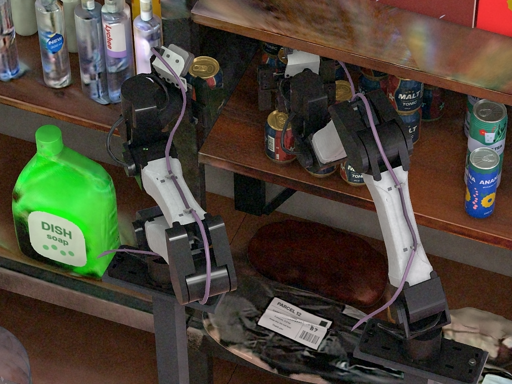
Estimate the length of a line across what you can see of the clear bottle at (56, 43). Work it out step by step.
Physical size ≈ 5.1 cm
Edges: (40, 45), (67, 42)
Size in pixels = sqrt((67 - 40)^2 + (45 - 42)^2) = 27 px
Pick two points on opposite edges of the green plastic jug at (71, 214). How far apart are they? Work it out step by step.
Physical size ≈ 24.5 cm
Edges: (15, 183), (120, 241)
Size in pixels = sqrt((120 - 15)^2 + (241 - 183)^2) = 120 px
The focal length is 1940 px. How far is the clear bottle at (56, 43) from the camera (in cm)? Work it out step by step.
Depth = focal length * physical size / size in pixels = 1940 * 5.1 / 27 = 366.4 cm
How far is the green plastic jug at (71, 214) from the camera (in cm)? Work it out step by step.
Depth = focal length * physical size / size in pixels = 1940 * 24.5 / 120 = 396.1 cm
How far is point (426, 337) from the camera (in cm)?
315.5
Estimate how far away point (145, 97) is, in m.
3.13
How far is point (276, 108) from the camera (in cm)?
357.2
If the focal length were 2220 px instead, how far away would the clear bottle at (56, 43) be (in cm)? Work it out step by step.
Depth = focal length * physical size / size in pixels = 2220 * 5.1 / 27 = 419.3 cm
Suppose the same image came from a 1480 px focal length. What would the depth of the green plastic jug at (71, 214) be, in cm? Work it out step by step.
Depth = focal length * physical size / size in pixels = 1480 * 24.5 / 120 = 302.2 cm
